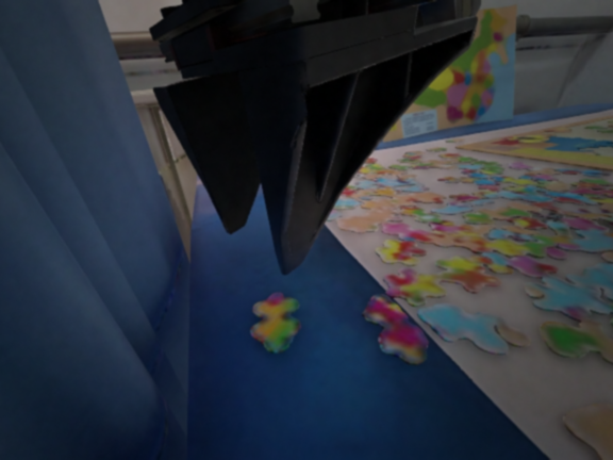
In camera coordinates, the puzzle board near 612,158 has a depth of 354 mm.
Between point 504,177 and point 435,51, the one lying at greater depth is point 504,177.
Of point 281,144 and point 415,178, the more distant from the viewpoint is point 415,178.
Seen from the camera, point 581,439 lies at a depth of 92 mm.
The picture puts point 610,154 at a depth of 367 mm.
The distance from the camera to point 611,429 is 95 mm.
